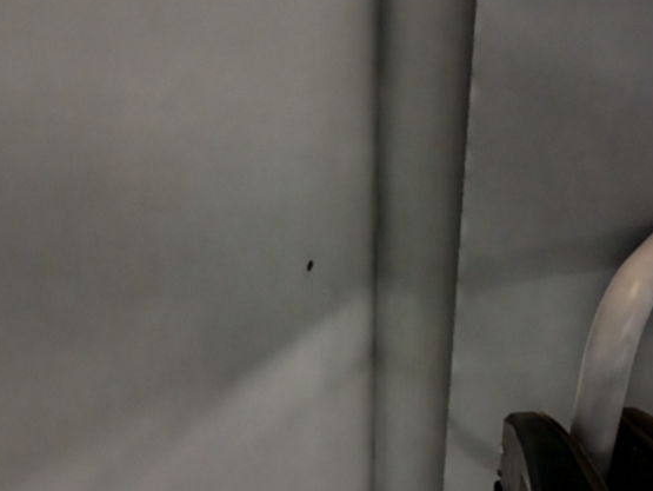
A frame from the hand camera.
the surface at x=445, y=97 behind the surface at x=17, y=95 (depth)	2.2 inches
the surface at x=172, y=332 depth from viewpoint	4.8 inches
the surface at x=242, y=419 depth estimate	5.7 inches
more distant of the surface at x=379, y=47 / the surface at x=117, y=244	The surface at x=379, y=47
